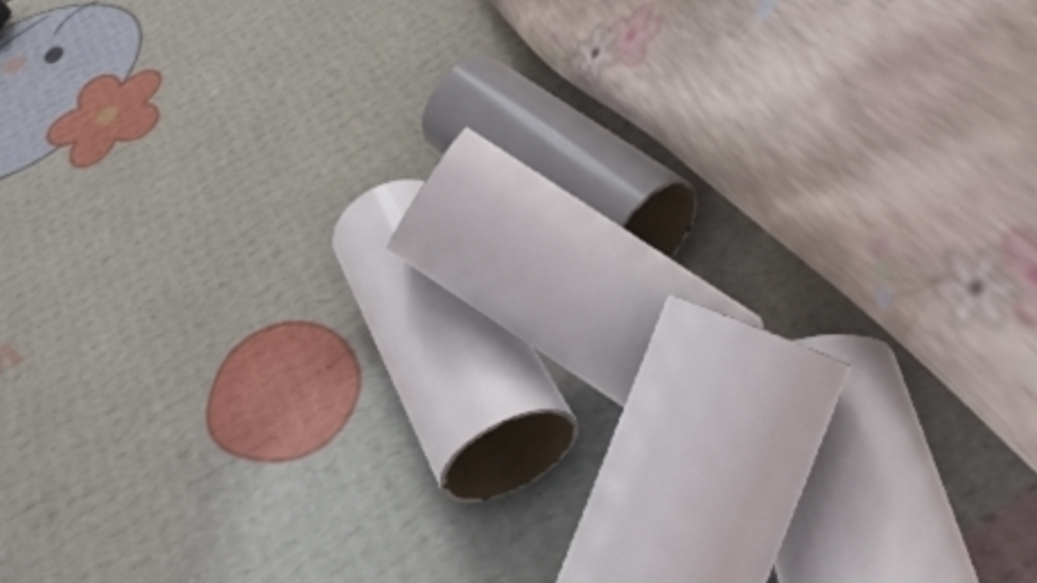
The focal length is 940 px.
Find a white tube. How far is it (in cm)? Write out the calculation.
Pixel: (536, 290)
Endpoints: (533, 347), (614, 223)
Size in pixels = √((614 - 533)² + (347 - 223)²) = 148 px
True size ≈ 4.2 cm
Depth = focal length × true size / size in pixels = 940 × 4.2 / 148 = 26.7 cm
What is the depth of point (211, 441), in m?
0.326
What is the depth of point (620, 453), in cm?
22.4
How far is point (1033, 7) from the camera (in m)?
0.193
